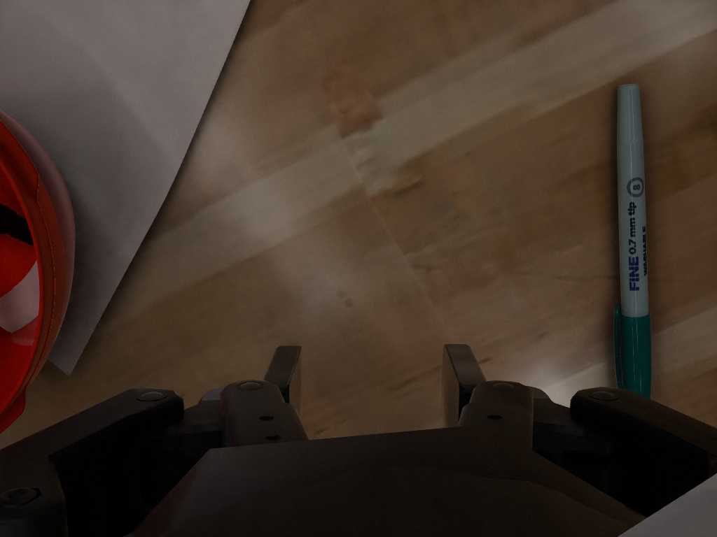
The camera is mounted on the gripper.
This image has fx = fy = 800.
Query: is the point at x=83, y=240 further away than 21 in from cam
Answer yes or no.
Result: no
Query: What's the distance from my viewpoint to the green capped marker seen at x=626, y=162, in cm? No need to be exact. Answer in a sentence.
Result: The green capped marker seen at x=626, y=162 sits 31 cm from the camera.
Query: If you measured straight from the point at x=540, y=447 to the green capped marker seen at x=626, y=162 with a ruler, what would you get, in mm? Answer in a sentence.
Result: Between the point at x=540, y=447 and the green capped marker seen at x=626, y=162, the distance is 187 mm.
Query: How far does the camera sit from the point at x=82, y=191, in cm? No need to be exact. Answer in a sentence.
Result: The distance from the camera to the point at x=82, y=191 is 32 cm.
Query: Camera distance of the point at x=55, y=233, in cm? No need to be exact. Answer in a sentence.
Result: The distance between the lens and the point at x=55, y=233 is 26 cm.
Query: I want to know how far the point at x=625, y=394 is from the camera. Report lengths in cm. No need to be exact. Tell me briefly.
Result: The point at x=625, y=394 sits 15 cm from the camera.
